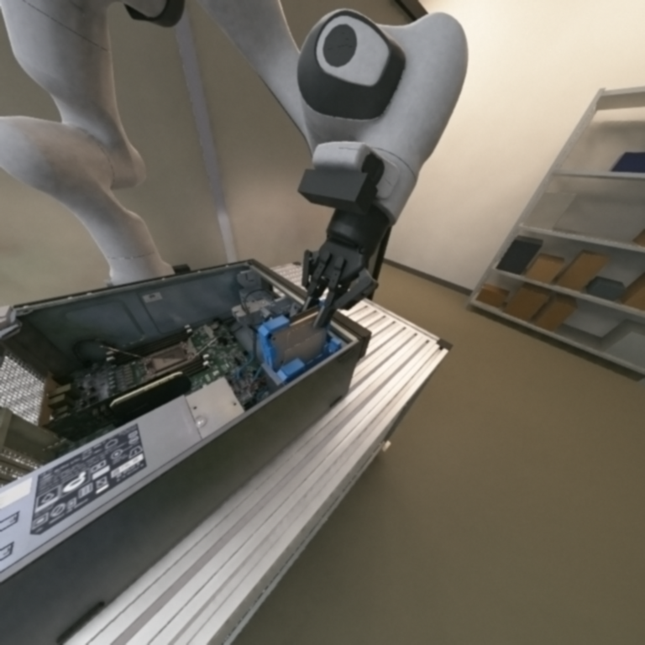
Query: Tell me by how much point [297, 100] is farther from the camera than point [218, 576]. Roughly is fine.
Result: 7 cm
Query: distance point [257, 348] and point [569, 441]
Roughly is fine.
Result: 198 cm
Query: What's farther from the viewpoint: point [257, 348] or the graphics card at pixel [123, 406]?
Result: point [257, 348]
Query: How far does point [363, 404] lie from the point of view of this shot? Roughly is fine.
Result: 42 cm
Query: If I'm looking through this camera, how far away is point [569, 441]? Roughly is fine.
Result: 121 cm
